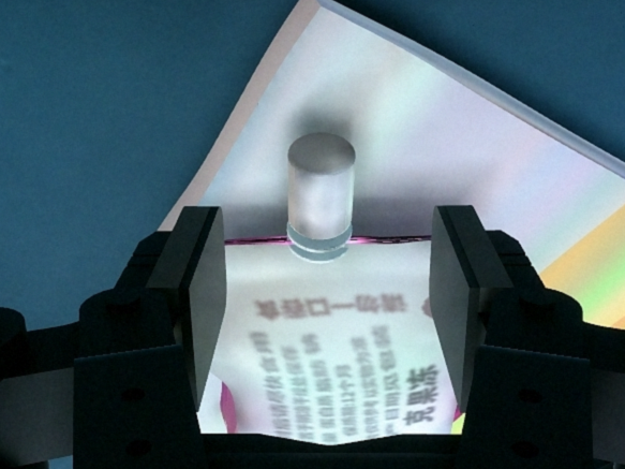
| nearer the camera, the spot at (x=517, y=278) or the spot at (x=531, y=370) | the spot at (x=531, y=370) |
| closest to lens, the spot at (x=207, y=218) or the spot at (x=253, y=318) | the spot at (x=207, y=218) |
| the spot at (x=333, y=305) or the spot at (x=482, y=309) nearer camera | the spot at (x=482, y=309) |
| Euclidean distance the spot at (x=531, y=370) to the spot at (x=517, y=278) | 1.8 in |
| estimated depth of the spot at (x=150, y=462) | 2.9 in |
